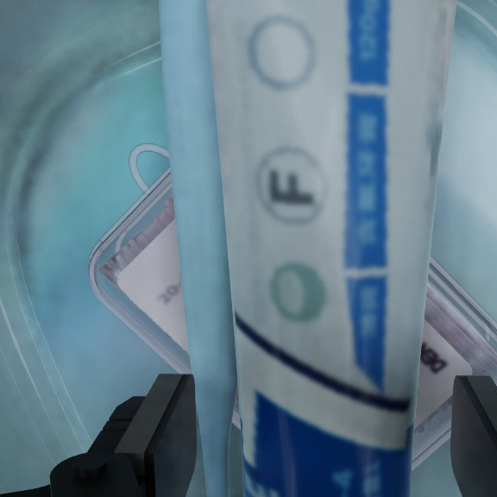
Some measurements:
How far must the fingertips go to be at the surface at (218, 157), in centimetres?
About 6.1 centimetres.

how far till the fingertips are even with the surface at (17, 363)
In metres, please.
The surface at (17, 363): 0.049 metres.

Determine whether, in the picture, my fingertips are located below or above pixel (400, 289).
In the picture, the fingertips are below pixel (400, 289).

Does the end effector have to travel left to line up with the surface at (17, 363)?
yes

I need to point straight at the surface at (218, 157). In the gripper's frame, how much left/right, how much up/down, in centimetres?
You'd move 2.3 centimetres to the left and 5.4 centimetres up.

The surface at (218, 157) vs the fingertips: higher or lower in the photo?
The surface at (218, 157) is higher in the photo.

